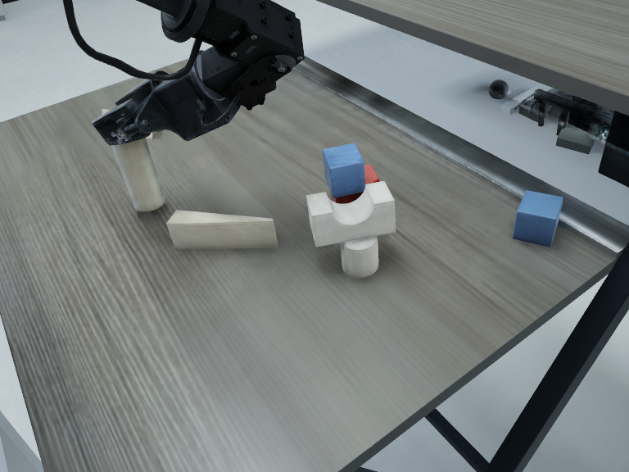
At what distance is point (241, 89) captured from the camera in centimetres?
40.9

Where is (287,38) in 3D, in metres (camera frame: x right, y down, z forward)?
(-0.018, -0.132, 0.375)

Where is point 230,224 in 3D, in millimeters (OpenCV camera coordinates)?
(-69, -10, 460)

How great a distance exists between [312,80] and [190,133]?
301mm

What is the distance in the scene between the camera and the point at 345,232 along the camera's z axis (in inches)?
16.38

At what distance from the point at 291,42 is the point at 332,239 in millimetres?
143

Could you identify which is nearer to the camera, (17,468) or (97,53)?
(97,53)

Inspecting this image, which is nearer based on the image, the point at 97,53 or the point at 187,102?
the point at 97,53

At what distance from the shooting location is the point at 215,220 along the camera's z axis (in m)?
0.461

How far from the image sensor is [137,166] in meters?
0.487

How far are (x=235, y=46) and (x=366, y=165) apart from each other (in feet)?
0.531

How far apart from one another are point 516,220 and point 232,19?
0.849 ft

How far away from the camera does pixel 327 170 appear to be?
1.476ft

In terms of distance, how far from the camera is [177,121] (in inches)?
17.43

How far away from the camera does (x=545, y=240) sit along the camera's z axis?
0.436 m

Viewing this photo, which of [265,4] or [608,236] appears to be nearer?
[265,4]

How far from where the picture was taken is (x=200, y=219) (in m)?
0.465
